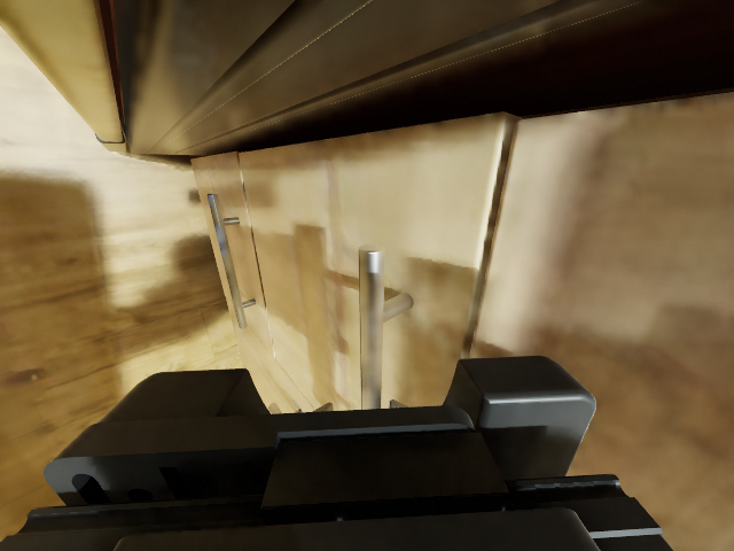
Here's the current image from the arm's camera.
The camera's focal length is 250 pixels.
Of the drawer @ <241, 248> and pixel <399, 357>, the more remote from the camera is the drawer @ <241, 248>.
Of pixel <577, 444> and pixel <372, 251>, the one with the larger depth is pixel <372, 251>.
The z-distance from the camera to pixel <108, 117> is 174mm.
